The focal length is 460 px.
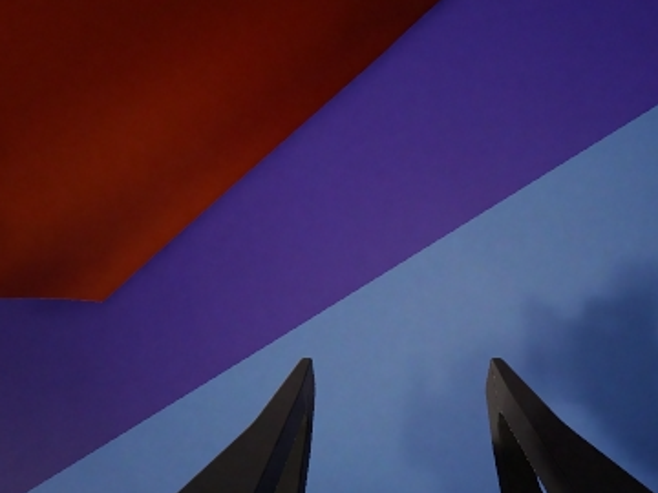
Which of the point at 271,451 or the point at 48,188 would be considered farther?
the point at 48,188

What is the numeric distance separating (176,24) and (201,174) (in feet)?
0.591

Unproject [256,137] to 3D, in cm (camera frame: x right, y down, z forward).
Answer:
(-7.5, -11.7, 51.6)

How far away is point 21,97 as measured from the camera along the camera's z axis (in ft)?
1.196

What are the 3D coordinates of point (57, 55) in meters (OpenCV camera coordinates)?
(-0.186, -0.132, 0.351)

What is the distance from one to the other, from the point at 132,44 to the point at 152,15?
2.8 cm

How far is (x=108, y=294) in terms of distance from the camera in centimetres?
63.3

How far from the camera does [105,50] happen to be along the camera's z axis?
0.363 meters

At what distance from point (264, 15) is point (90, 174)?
0.214 metres

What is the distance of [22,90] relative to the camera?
361 mm

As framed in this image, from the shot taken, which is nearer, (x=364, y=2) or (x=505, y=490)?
(x=505, y=490)

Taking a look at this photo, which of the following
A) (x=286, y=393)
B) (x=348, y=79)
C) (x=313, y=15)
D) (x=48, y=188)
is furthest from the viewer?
(x=348, y=79)

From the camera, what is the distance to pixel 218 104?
1.476 feet

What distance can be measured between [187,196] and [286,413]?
0.475m

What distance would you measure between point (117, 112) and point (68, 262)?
0.213m

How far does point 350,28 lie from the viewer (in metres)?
0.444

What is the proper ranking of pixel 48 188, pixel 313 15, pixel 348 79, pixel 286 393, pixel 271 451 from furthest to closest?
1. pixel 348 79
2. pixel 48 188
3. pixel 313 15
4. pixel 286 393
5. pixel 271 451

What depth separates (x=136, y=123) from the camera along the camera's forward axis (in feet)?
1.405

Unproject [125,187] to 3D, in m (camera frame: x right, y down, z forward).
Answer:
(-0.198, -0.057, 0.484)

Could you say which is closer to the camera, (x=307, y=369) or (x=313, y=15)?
(x=307, y=369)

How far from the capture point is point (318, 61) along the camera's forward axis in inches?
18.16

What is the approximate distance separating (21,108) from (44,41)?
0.198ft

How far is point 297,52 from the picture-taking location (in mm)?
438
